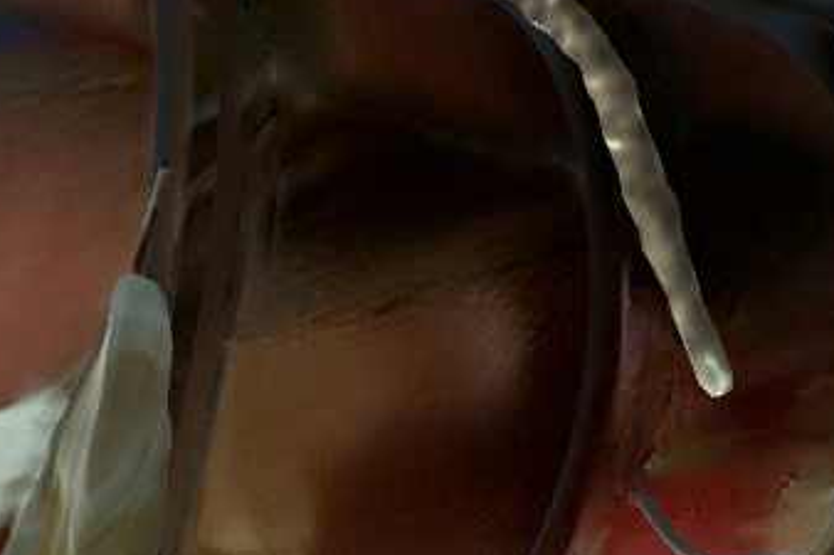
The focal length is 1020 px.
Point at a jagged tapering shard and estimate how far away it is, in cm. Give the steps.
Position in the image: (112, 506)
Edge pixels: (32, 492), (165, 519)
Size in pixels = sqrt((165 - 32)**2 + (519 - 492)**2) = 136 px
True size ~ 2.1 cm
Depth = focal length * true size / size in pixels = 1020 * 2.1 / 136 = 15.8 cm
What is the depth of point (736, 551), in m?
0.28
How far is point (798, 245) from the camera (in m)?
0.27
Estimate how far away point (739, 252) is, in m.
0.26
